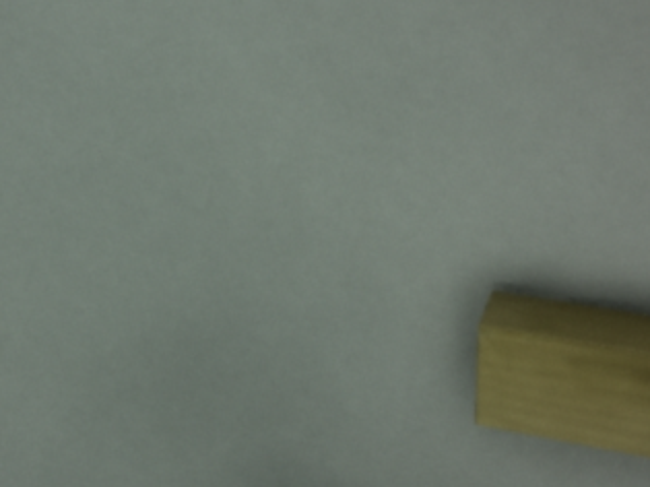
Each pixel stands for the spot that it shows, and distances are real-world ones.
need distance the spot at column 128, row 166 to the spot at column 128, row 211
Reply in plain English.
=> 1.3cm or so.
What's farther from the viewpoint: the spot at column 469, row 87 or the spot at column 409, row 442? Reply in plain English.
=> The spot at column 409, row 442.
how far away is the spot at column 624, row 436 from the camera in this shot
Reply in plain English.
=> The camera is 34.1cm from the spot at column 624, row 436.
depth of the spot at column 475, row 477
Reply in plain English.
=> Depth: 38.0cm.
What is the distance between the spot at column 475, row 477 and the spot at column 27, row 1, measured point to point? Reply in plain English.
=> I'd say 15.5cm.
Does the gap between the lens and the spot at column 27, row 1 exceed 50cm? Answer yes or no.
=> no
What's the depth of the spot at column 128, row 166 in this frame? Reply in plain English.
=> That's 36.0cm.
